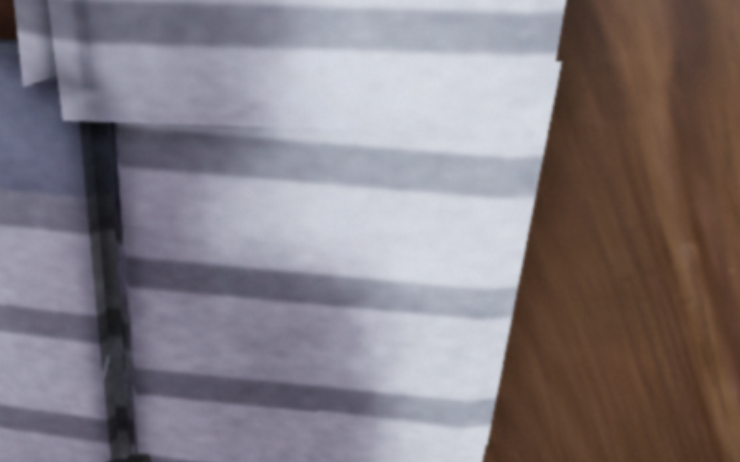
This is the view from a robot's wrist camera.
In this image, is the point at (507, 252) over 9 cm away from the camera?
Yes.

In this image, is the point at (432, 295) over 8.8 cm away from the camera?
Yes.

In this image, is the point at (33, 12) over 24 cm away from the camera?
No.

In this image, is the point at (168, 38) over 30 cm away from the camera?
No.

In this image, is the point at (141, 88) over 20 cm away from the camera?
No.

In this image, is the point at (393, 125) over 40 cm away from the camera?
No.

